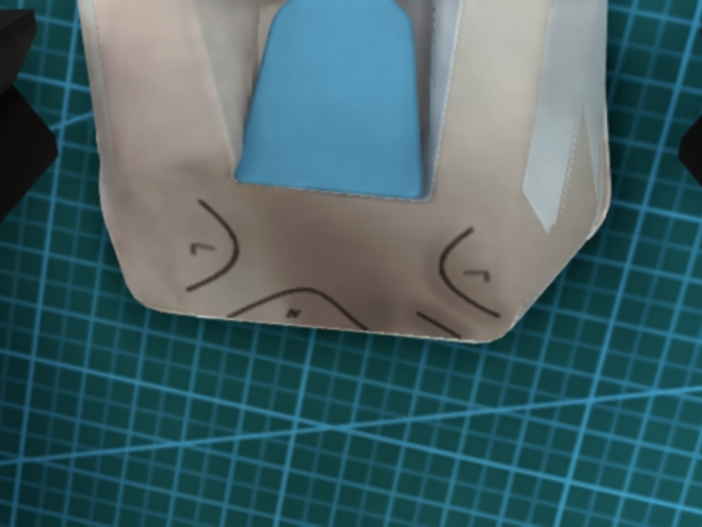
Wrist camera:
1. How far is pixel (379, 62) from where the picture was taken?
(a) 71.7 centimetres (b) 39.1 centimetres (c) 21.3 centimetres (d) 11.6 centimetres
d
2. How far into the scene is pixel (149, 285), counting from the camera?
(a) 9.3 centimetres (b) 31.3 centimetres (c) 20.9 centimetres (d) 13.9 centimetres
d
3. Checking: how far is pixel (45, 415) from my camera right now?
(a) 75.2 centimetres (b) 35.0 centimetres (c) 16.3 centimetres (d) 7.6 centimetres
c
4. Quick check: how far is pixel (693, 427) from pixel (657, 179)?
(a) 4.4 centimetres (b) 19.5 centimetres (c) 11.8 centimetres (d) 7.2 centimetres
a
